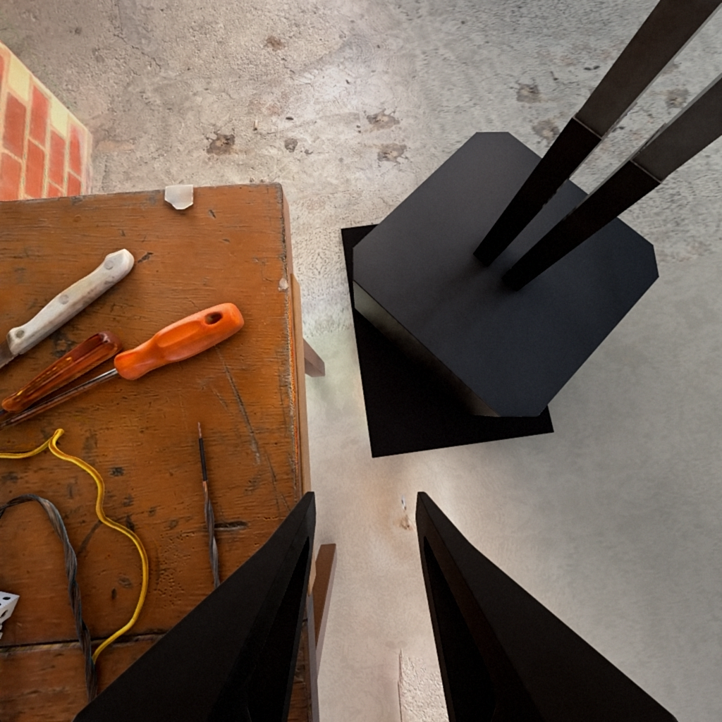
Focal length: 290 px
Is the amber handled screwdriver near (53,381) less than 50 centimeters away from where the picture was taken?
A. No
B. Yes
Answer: B.
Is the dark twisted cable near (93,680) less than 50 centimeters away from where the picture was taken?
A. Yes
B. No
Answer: A.
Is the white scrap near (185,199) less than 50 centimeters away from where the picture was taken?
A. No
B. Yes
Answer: B.
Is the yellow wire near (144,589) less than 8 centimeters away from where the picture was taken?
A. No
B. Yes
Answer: A.
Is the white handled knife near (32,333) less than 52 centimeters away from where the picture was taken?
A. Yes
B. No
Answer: A.
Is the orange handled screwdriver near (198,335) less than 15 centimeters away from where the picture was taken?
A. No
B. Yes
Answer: A.
